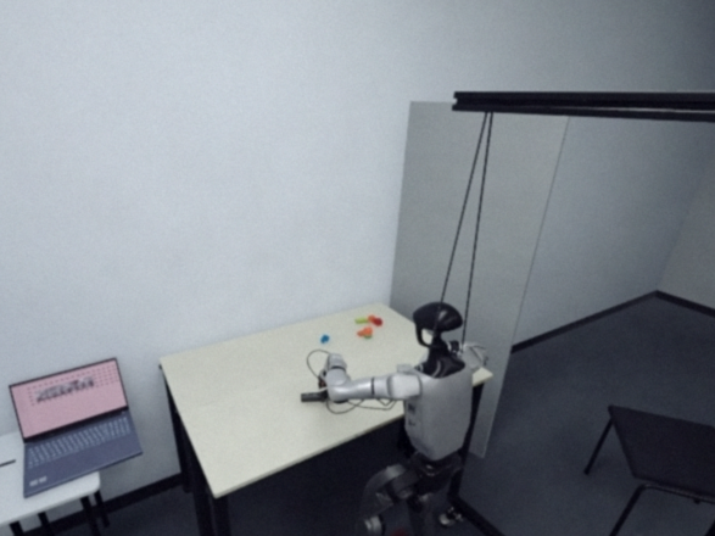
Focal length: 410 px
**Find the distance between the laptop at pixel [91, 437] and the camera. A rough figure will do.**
Looks like 5 ft.

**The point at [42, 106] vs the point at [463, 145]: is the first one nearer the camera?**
Yes.

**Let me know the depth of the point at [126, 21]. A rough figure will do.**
Looks like 4 ft.

